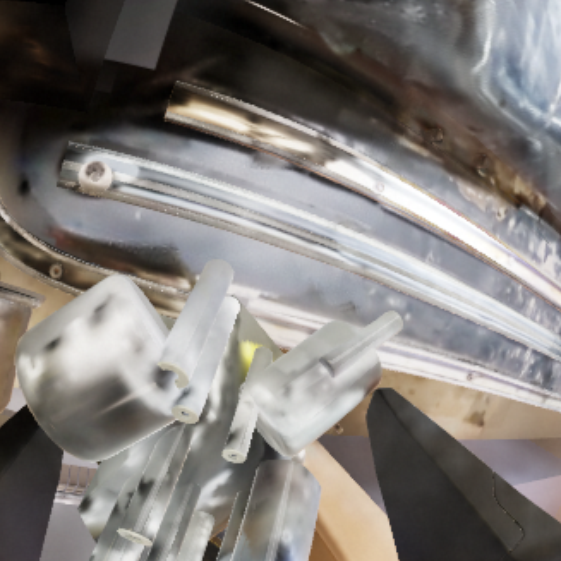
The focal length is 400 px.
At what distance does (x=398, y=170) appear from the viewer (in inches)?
8.73

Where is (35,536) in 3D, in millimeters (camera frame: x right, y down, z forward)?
(-47, 51, 57)

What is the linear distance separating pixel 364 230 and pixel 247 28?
12.2 centimetres

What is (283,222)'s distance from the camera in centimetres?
18.8

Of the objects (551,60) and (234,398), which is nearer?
(234,398)

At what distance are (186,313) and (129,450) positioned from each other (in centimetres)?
3.0

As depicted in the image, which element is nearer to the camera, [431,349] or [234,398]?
[234,398]

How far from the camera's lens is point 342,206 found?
0.210 m

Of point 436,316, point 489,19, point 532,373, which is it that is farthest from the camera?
point 532,373

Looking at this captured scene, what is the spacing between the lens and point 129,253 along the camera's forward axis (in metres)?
0.172

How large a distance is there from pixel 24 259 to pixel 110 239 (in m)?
0.040

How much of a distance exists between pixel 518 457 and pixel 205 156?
0.769 m

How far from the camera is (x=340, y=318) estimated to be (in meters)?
0.219

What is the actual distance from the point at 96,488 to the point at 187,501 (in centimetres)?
1.8

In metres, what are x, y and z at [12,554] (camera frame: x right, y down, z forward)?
(-0.046, 0.049, 0.048)

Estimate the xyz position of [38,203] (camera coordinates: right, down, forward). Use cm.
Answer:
(-10.5, -3.7, 15.3)

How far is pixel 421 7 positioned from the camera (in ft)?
0.515

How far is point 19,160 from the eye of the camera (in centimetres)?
14.7

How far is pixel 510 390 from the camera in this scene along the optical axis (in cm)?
28.4

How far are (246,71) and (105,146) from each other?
0.078 metres

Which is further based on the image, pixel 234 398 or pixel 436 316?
pixel 436 316

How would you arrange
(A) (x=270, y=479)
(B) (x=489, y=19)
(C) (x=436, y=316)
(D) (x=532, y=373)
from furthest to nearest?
(D) (x=532, y=373)
(C) (x=436, y=316)
(B) (x=489, y=19)
(A) (x=270, y=479)

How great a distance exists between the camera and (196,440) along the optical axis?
6.9cm
